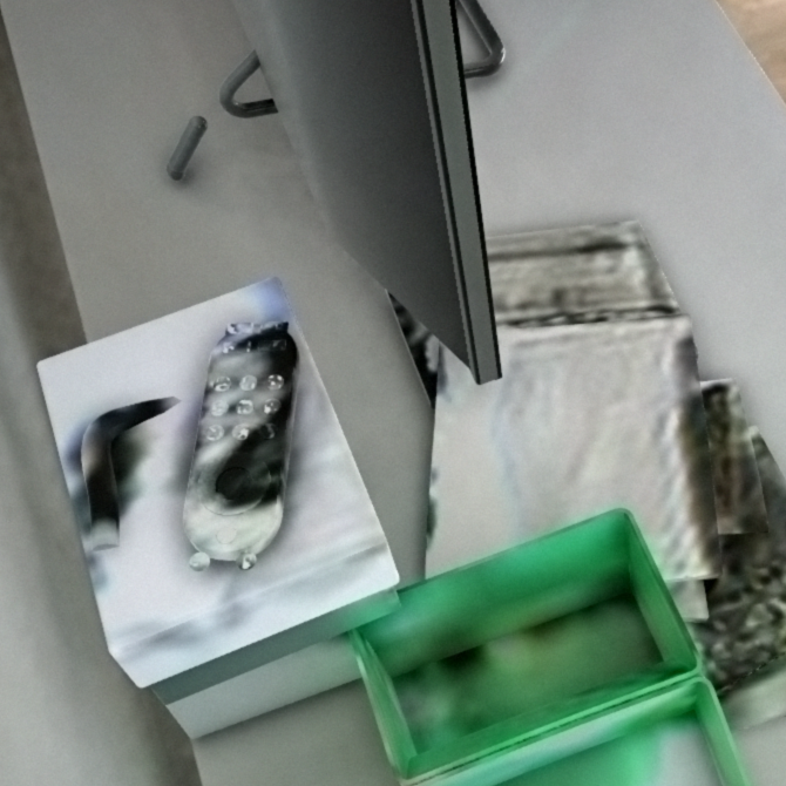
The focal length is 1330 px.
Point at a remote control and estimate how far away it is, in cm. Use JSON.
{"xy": [246, 494], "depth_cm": 52.6}
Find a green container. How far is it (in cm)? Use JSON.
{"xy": [541, 692], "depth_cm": 64.5}
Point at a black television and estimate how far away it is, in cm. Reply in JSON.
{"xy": [388, 175], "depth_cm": 60.7}
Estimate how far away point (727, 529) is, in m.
0.687
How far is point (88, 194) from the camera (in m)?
0.825
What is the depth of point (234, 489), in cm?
52.7
